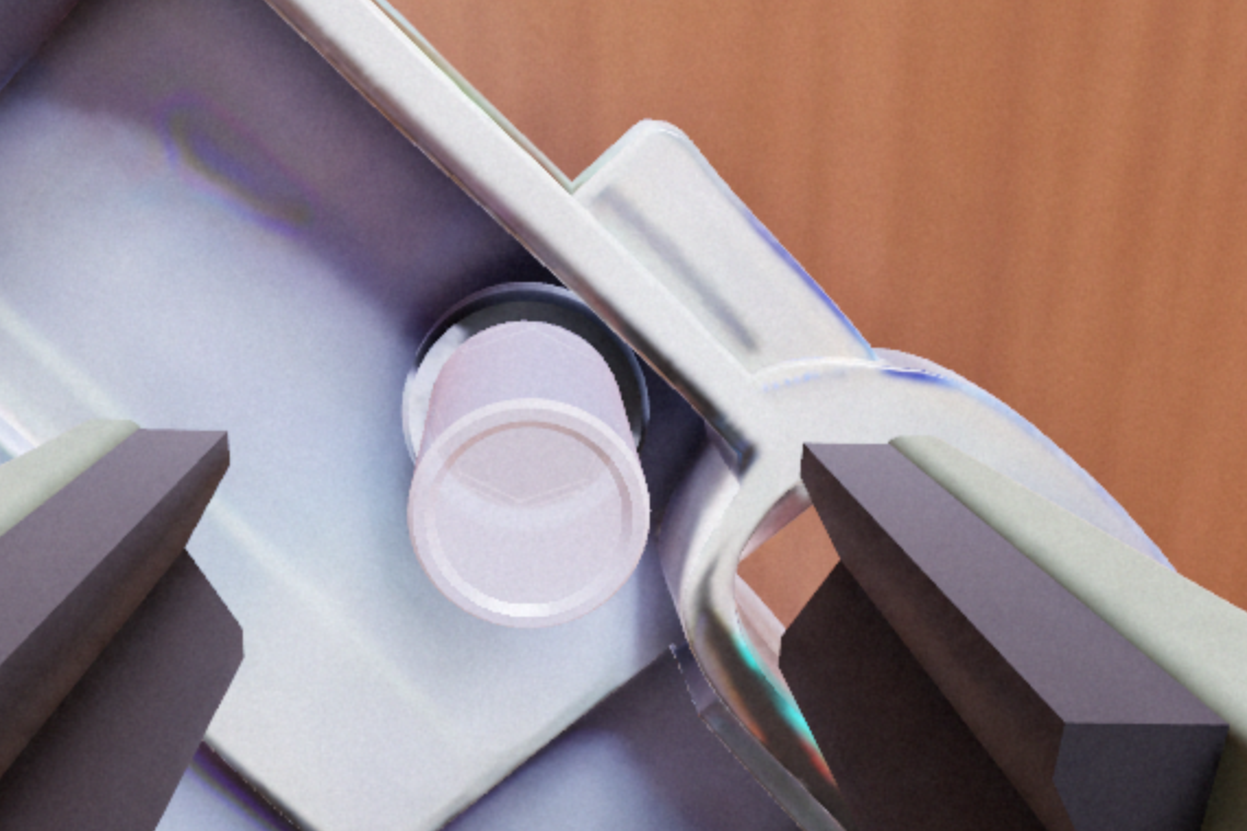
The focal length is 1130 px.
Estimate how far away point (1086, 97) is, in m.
0.211
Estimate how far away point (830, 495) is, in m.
0.088
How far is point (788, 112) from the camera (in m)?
0.212
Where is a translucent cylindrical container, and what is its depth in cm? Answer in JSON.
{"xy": [541, 414], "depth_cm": 11.5}
